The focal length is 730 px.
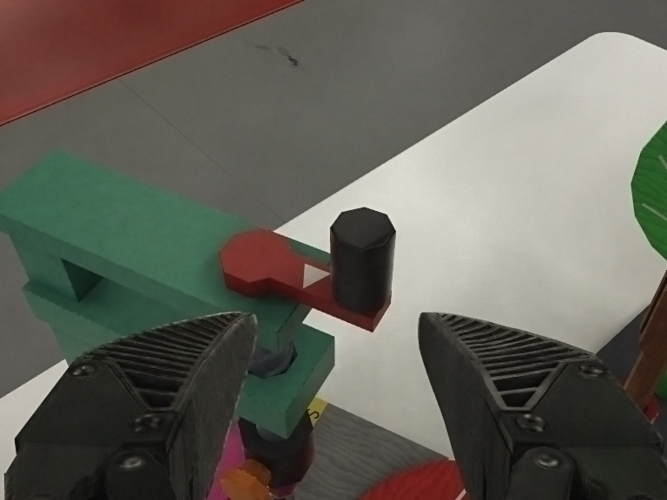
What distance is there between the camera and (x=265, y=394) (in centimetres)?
27.8

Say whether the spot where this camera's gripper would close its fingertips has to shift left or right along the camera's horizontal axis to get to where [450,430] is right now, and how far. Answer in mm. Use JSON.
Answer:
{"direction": "right", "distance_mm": 25}

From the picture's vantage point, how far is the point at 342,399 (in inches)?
21.12

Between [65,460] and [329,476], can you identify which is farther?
[329,476]

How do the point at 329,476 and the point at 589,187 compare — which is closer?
the point at 329,476

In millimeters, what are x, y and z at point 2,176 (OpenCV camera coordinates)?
(-882, -195, 1949)

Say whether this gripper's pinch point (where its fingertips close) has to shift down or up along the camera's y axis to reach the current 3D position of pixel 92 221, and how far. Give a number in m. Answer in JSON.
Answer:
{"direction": "up", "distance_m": 0.032}

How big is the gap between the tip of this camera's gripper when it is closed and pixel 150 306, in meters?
0.136

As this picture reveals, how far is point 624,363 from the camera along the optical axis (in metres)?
0.545

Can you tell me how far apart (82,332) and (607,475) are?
0.254m

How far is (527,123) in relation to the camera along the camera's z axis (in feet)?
2.527

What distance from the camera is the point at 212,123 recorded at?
2.106 m

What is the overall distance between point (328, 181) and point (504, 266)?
1315mm

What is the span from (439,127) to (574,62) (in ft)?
4.059

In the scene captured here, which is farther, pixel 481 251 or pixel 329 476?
pixel 481 251

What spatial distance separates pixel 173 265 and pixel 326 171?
5.592ft

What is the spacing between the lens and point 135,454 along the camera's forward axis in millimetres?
113

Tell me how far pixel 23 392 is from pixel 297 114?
167.4 centimetres

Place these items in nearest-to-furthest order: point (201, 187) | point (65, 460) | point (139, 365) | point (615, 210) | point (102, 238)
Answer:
point (65, 460), point (139, 365), point (102, 238), point (615, 210), point (201, 187)

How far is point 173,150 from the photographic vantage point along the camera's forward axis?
2.020m

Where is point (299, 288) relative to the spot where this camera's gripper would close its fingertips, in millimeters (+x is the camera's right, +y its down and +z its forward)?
(-12, -9, 43)

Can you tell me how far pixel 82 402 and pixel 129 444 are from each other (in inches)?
0.71

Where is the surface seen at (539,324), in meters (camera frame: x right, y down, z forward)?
(0.165, 0.059, 0.585)

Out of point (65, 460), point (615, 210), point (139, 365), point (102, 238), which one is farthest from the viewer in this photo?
point (615, 210)

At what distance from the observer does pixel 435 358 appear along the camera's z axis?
6.97 inches

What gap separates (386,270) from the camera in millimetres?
219

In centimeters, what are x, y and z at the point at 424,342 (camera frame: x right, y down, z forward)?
(2.3, 2.4, 18.6)
